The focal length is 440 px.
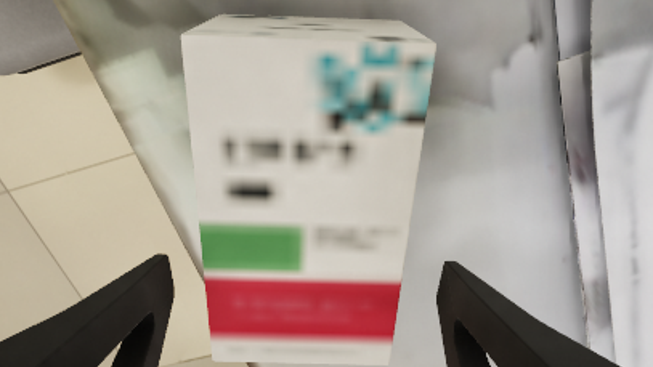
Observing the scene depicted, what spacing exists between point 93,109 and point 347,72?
3.191ft

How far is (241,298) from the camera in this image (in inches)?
4.45

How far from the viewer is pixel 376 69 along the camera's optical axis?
88mm

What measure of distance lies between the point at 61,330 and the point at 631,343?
17.4 centimetres

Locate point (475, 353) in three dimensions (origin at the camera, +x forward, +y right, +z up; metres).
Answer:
(0.103, 0.034, -0.039)

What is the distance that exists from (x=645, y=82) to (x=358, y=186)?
8.2 cm

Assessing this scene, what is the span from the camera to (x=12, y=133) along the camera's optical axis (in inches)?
36.78

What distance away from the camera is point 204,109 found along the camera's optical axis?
91 mm

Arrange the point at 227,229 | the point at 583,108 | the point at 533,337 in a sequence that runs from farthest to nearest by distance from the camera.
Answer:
the point at 583,108
the point at 227,229
the point at 533,337

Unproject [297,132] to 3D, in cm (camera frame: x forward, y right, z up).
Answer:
(9.3, -0.6, 1.1)

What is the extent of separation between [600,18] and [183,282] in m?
1.14

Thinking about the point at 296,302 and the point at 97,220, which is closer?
the point at 296,302

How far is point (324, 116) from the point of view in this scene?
9.2 centimetres

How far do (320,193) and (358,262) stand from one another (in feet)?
0.07

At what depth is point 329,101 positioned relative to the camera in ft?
0.30

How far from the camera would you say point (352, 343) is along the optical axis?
12.1 centimetres

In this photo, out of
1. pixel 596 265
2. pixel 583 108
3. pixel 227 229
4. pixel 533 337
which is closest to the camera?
pixel 533 337

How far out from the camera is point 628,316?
5.92 inches

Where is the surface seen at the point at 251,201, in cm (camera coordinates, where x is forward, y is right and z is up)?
(10.0, -1.7, -0.4)

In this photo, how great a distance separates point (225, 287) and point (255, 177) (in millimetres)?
33

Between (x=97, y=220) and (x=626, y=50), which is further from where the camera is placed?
(x=97, y=220)

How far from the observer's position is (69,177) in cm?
98.2

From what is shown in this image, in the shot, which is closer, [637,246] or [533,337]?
[533,337]
